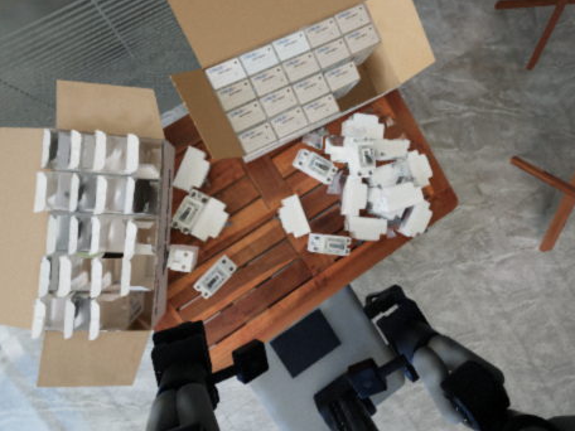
distance camera the packed carton located at <249, 141>
Use m. Just the number. Answer: 0.548
Range to the circuit breaker located at <174, 255>? Use m. Just the number. Answer: 0.551
what depth is the open carton located at <96, 279> at
Use m. Just the number. Answer: 0.489
